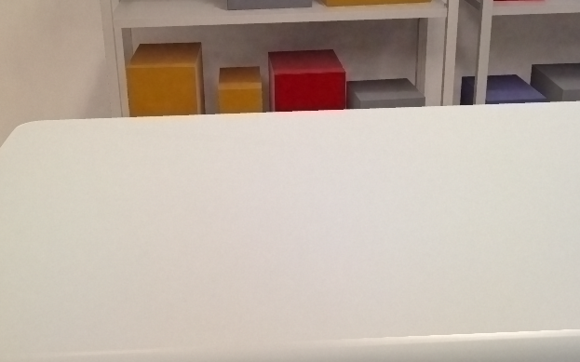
| the point at <188, 355>/the point at <241, 234> farther from lens | the point at <241, 234> |
| the point at <477, 128>-the point at <258, 209> closer to camera | the point at <258, 209> |
| dist the point at <505, 344> to the point at <258, 209> | 2.9 inches |
| the point at <33, 173> / the point at <241, 234> distance | 2.8 inches |
